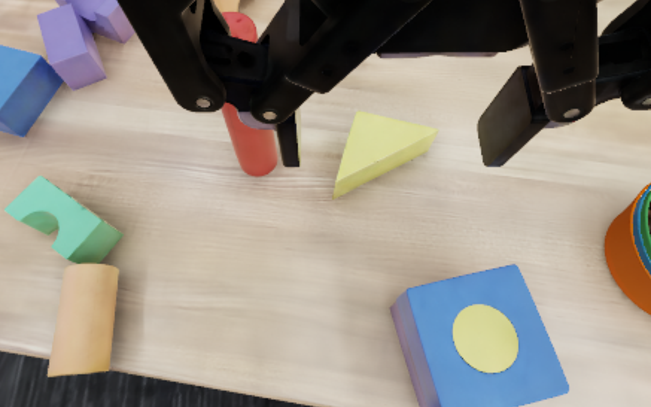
Operator: i need the depth for the small green block at (39, 196)
Options: 99 mm | 307 mm | 56 mm | 174 mm
Robot: 307 mm
Operator: What is the depth value of the orange bowl at (632, 281)?
Options: 154 mm | 301 mm
Robot: 301 mm
Operator: How far back from the lens is the light orange cylinder block at (87, 336)?
Options: 498 mm | 271 mm | 916 mm
Robot: 271 mm
Operator: Distance of the surface at (490, 360) from the lens?
Options: 110 mm | 1055 mm | 234 mm | 496 mm
Robot: 234 mm
Operator: At what distance from the camera does the surface at (532, 160) appear?
Options: 115 mm | 205 mm | 64 mm | 367 mm
Robot: 367 mm
Operator: Which is the more distant of the surface at (231, 51) and the surface at (364, 339)?
Options: the surface at (231, 51) | the surface at (364, 339)
Robot: the surface at (364, 339)
